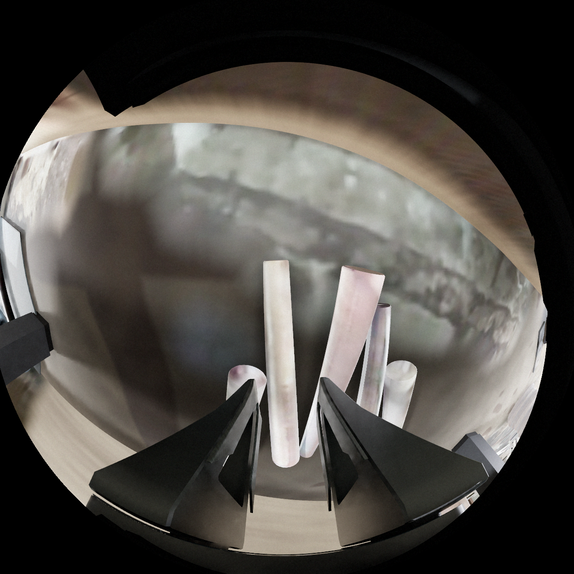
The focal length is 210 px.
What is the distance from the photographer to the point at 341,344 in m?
0.10

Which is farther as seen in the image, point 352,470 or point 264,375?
point 264,375

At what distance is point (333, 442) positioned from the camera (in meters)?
0.07

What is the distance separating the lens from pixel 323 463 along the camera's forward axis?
6.3 centimetres

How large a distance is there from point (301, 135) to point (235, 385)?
0.15 metres

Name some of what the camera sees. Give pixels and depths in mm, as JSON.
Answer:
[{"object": "pale pink tapered rod", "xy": [338, 359], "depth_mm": 104}]

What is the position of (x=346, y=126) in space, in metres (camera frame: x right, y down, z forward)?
(0.029, -0.080, 0.077)

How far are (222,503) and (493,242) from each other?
0.23 m

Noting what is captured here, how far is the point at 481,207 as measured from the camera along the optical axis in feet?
0.27

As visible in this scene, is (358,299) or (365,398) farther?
(365,398)

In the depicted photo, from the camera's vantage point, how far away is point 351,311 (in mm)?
97

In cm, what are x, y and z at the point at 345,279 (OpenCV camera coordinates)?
(2.9, -0.4, 9.9)

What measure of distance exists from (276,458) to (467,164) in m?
0.23

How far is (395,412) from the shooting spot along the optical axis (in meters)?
0.12

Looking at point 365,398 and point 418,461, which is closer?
point 418,461

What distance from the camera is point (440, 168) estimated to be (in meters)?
0.07

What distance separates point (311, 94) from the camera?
60 mm

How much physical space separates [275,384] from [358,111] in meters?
0.15
